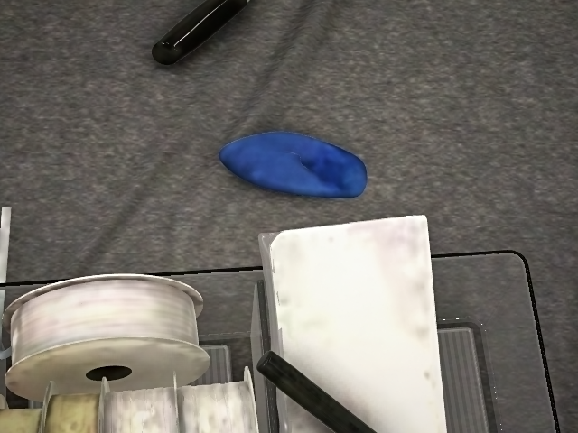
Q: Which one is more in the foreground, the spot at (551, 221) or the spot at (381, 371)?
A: the spot at (381, 371)
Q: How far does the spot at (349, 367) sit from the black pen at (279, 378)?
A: 3.7 cm
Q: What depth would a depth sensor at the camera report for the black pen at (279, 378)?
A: 47.0 cm
